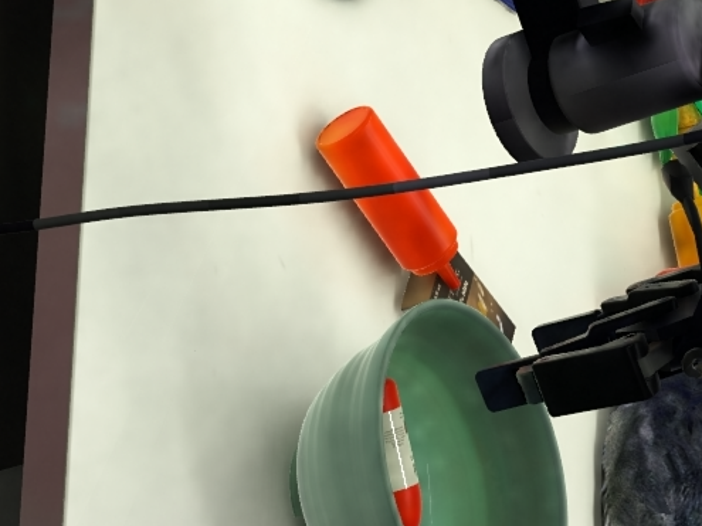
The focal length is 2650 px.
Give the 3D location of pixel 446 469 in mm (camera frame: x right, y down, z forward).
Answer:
(49, 106, 1361)

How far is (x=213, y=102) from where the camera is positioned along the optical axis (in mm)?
1330

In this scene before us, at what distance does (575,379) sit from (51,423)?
0.781 ft

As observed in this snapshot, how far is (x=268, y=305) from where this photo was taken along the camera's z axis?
4.351 ft

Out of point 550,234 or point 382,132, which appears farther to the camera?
point 550,234

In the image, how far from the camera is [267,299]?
4.351ft

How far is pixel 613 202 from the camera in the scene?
65.78 inches

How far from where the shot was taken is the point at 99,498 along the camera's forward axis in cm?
117.8

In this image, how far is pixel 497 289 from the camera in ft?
4.99

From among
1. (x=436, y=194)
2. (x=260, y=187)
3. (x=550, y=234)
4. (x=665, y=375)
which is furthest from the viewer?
(x=550, y=234)

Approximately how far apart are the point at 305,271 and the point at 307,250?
0.01m

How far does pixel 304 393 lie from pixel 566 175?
353mm

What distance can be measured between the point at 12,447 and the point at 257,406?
1063 millimetres

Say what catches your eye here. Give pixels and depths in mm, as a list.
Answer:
- red toy squeeze bottle (427, 247): 1405 mm

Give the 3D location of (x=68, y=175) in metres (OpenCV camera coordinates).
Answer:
(-0.132, -0.041, 1.232)

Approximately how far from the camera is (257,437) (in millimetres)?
1290

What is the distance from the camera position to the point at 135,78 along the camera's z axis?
128.0 cm

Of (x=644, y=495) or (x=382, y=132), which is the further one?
(x=644, y=495)
